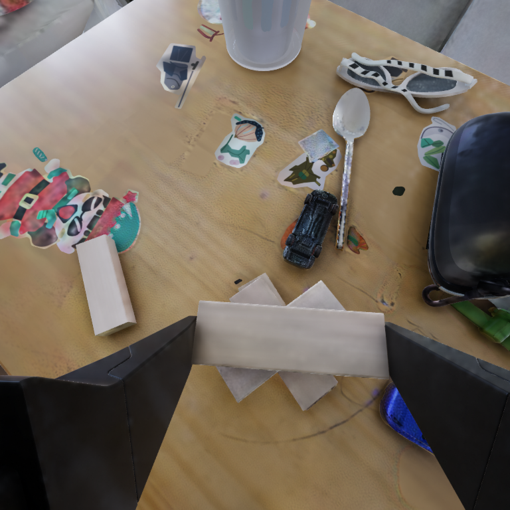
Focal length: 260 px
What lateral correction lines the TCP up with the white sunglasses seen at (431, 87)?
Right 0.162m.
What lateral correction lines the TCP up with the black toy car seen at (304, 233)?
Right 0.024m.
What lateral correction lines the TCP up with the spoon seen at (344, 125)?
Right 0.073m.
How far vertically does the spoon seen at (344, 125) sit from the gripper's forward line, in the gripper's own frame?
Up 0.123m.
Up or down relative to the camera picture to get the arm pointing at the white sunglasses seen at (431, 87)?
Up.
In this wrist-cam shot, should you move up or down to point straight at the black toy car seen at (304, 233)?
Up.
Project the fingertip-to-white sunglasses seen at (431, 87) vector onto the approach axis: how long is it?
About 0.197m.
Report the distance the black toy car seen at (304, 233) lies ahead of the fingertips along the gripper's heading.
About 0.099m.
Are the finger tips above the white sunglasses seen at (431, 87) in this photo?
No.
